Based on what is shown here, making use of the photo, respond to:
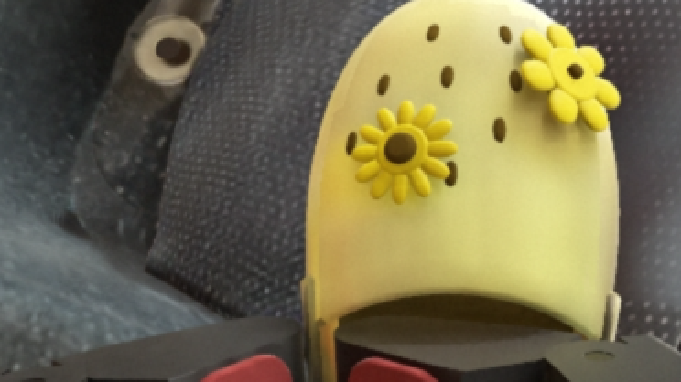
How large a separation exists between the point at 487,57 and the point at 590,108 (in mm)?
28

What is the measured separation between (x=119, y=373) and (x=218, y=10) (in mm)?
505

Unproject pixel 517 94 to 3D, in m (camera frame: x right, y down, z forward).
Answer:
(0.043, -0.023, 0.178)

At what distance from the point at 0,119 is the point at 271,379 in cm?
43.8

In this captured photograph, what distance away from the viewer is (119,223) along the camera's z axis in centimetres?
54.8

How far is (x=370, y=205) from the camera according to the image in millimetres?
176

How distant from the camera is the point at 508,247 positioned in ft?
0.541

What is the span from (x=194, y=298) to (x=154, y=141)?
0.198 meters

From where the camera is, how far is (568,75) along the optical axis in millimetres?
180

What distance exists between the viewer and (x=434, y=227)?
168 mm

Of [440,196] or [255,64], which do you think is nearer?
[440,196]

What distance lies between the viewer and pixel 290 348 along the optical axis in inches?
6.93

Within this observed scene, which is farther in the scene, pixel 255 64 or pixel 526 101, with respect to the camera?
pixel 255 64

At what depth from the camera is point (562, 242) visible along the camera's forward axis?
16.9 centimetres

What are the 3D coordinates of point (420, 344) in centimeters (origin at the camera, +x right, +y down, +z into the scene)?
(1.8, 3.4, 16.3)

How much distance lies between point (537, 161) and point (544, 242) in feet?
0.063

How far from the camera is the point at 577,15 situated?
15.58 inches

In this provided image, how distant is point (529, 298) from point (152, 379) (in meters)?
0.083

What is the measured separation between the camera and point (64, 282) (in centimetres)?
38.0

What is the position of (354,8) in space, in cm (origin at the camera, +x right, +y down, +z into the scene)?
(0.9, -11.3, 46.7)
